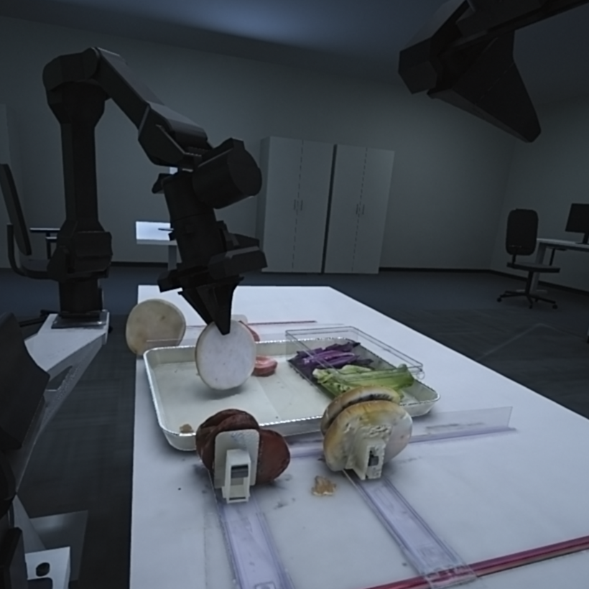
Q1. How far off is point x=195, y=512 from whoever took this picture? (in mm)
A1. Around 345 mm.

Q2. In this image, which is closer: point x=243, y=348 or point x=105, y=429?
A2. Point x=243, y=348.

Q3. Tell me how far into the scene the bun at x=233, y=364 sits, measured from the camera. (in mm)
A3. Around 554 mm.

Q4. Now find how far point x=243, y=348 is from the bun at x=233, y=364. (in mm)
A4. Around 27 mm.

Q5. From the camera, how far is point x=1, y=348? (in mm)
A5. Around 169 mm.

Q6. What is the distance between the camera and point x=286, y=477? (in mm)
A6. Around 403 mm.

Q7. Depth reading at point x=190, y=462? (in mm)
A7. Around 410 mm.

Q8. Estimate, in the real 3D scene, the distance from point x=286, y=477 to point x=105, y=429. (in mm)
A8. Around 1634 mm.

